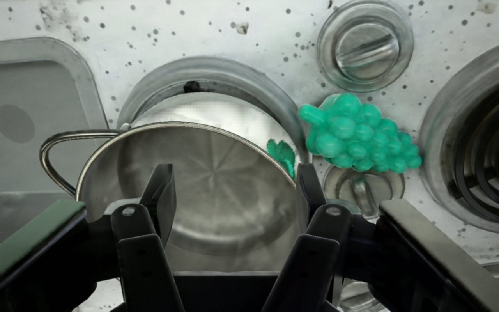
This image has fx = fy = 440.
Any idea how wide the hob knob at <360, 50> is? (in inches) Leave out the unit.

1.3

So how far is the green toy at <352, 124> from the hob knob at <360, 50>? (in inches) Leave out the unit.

1.6

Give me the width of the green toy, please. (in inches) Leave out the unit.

1.6

